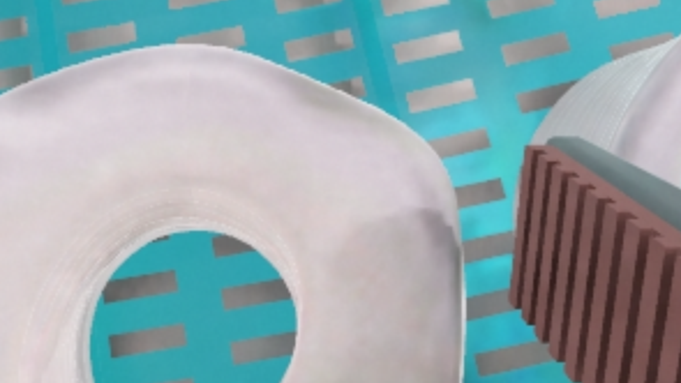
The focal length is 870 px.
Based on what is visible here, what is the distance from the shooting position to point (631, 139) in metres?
0.135

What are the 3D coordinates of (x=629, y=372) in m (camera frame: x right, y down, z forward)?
(0.025, 0.016, 0.082)

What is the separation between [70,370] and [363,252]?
0.048 m

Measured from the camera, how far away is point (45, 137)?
10.2 centimetres

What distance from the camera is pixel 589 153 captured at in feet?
0.318

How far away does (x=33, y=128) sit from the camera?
102 mm

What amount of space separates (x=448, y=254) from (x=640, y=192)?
3.2cm

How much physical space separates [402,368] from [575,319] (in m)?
0.025

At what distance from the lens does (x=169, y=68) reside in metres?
0.109

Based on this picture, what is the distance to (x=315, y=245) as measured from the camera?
4.43 inches

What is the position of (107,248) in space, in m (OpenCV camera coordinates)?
(-0.032, 0.008, 0.119)

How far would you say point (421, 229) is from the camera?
0.373 ft

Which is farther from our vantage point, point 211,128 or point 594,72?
point 594,72

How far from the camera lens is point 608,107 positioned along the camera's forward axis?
0.493ft

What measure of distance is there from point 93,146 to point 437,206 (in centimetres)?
4.5

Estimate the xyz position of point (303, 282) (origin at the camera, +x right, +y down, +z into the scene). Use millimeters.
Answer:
(-5, 12, 113)

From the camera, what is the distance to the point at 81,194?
0.103 meters
